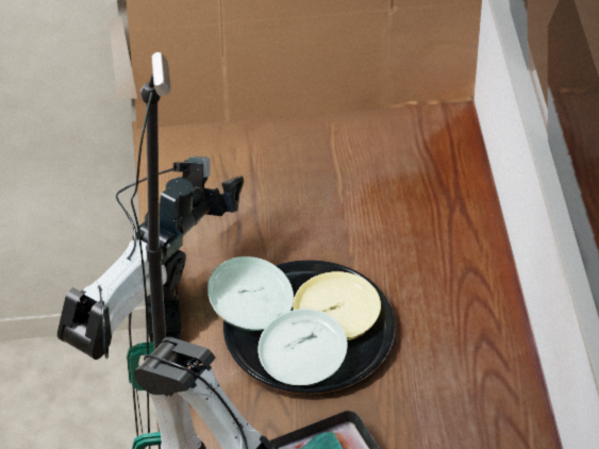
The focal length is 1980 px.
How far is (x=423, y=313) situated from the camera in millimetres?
4223

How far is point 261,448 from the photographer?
11.895ft

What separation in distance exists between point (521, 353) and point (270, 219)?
65.5 cm

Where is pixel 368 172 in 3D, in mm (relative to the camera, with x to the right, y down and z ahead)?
(157, -117, 4511)

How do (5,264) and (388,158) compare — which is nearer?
(388,158)

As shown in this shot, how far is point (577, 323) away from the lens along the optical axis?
12.287ft

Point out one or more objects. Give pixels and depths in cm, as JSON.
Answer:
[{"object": "pale green dirty plate", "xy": [315, 341], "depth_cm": 413.8}]

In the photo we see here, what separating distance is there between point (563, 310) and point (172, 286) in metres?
0.83

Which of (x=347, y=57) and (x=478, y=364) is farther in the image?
(x=347, y=57)

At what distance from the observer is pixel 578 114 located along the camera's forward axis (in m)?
3.74

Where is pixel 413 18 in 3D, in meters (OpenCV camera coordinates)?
(0.257, -0.464, 4.467)

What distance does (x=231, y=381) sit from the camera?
409.8 centimetres

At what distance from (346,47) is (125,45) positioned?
0.50 m

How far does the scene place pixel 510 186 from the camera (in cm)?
430.9

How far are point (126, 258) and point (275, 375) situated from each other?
396 mm

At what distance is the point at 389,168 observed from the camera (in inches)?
177.98

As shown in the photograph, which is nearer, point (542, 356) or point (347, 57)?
point (542, 356)

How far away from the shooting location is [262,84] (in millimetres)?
4558
